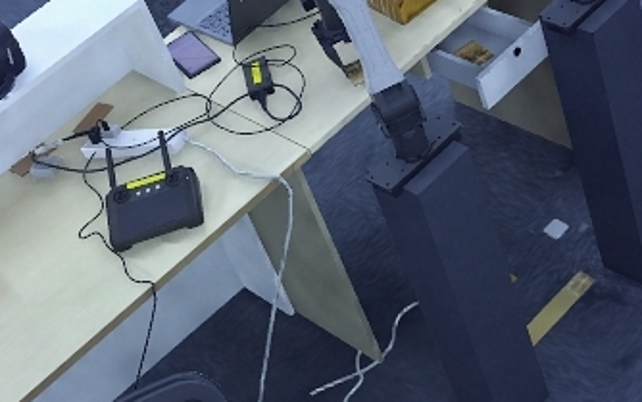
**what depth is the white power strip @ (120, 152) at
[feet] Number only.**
9.6

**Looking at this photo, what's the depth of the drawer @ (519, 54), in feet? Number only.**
9.3

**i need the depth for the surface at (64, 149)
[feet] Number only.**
9.9

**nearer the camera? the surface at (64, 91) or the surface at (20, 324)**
surface at (20, 324)

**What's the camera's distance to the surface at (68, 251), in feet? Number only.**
9.1

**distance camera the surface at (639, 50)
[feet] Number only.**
9.3

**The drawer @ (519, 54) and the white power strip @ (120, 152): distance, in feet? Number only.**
2.8

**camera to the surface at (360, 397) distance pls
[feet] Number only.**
10.6

